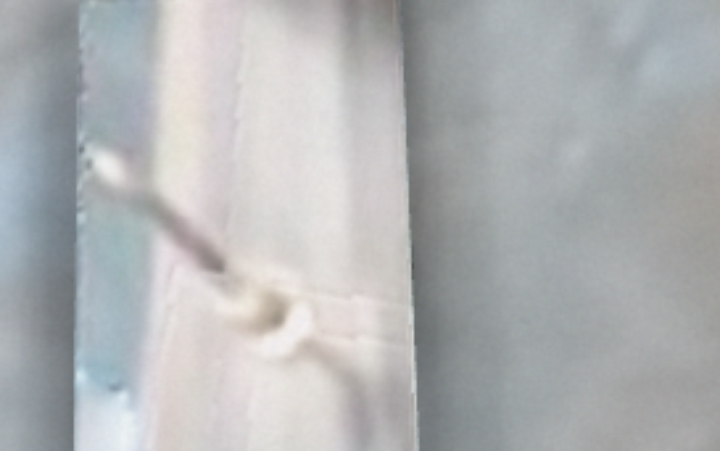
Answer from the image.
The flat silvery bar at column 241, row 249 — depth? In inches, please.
6.9 inches.

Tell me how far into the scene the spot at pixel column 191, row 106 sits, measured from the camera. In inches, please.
7.2 inches.

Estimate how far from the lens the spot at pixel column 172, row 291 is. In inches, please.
6.8 inches.

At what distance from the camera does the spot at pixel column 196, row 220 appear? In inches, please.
7.0 inches.

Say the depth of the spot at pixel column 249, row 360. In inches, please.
6.7 inches.

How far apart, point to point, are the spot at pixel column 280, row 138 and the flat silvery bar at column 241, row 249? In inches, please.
0.5 inches.

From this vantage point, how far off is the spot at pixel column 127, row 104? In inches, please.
7.1 inches.

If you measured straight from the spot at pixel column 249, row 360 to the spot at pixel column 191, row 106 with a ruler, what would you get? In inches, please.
1.1 inches.

